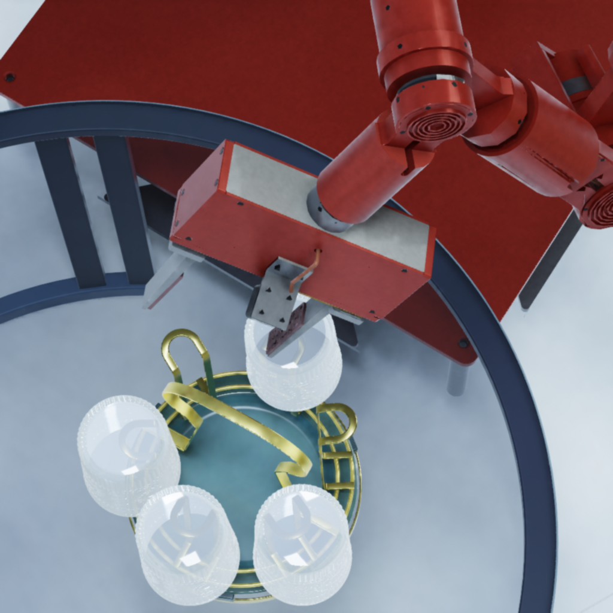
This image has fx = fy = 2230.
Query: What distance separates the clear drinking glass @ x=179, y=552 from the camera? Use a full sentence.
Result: The distance between the lens and the clear drinking glass @ x=179, y=552 is 5.5ft.
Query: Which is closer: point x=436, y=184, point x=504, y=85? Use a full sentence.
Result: Comparing point x=436, y=184 and point x=504, y=85, the smaller distance from the camera belongs to point x=504, y=85.
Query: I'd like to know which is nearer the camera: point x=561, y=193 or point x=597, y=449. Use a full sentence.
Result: Of point x=561, y=193 and point x=597, y=449, the camera is closer to point x=561, y=193.
